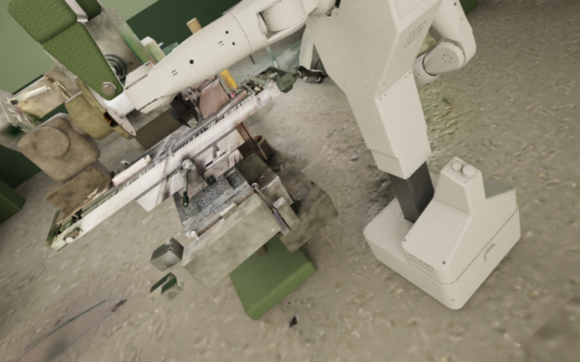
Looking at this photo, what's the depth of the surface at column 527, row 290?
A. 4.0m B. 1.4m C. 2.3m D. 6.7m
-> B. 1.4m
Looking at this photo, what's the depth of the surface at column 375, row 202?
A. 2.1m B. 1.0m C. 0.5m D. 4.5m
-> A. 2.1m
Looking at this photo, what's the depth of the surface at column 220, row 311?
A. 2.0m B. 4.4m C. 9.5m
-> A. 2.0m
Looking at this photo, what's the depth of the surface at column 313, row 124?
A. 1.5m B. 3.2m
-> B. 3.2m
